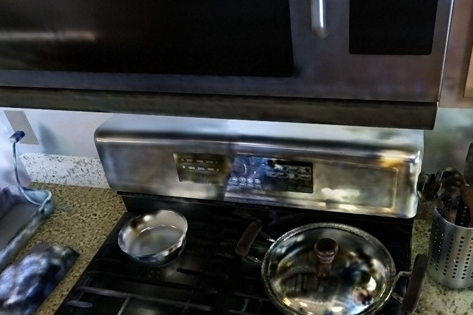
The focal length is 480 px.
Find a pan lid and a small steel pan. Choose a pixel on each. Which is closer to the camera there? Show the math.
Pan lid: pixel (326, 264), depth ≈ 95.1 cm
Small steel pan: pixel (157, 239), depth ≈ 120.9 cm
Depths: 95.1 < 120.9
Closer to the camera: pan lid
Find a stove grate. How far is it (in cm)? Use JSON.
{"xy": [65, 310], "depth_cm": 108.6}
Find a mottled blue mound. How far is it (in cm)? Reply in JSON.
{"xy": [19, 286], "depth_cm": 114.3}
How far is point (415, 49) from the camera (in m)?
0.560
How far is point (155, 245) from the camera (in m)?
1.191
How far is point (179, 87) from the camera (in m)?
0.686
